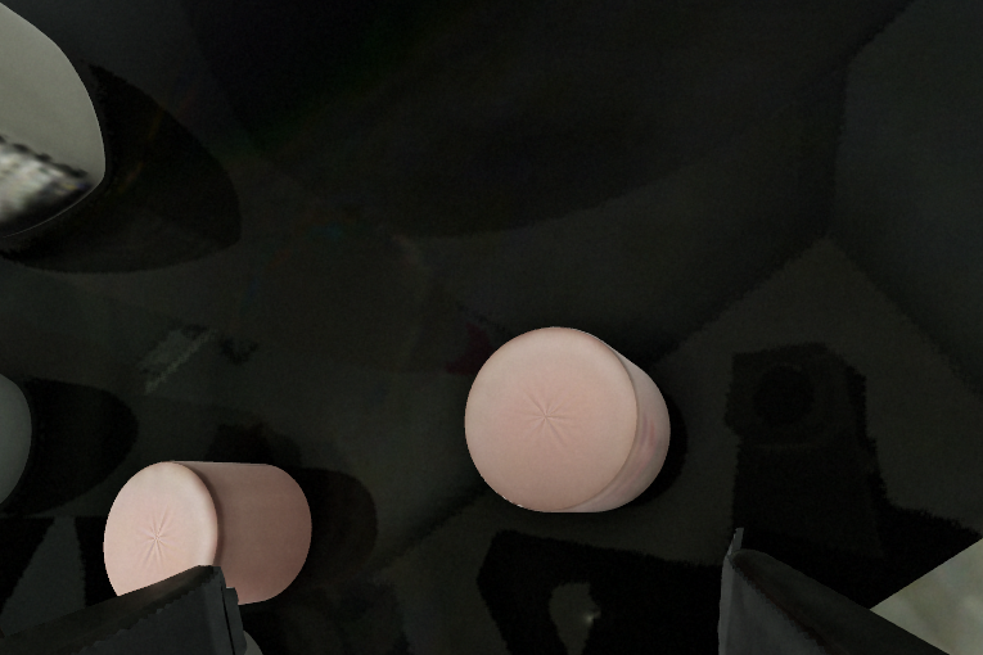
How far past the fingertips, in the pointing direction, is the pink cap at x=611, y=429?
1.1 cm.
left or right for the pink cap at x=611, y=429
Right.
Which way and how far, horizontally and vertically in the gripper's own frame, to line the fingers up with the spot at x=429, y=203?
Left 1.4 cm, up 3.8 cm.
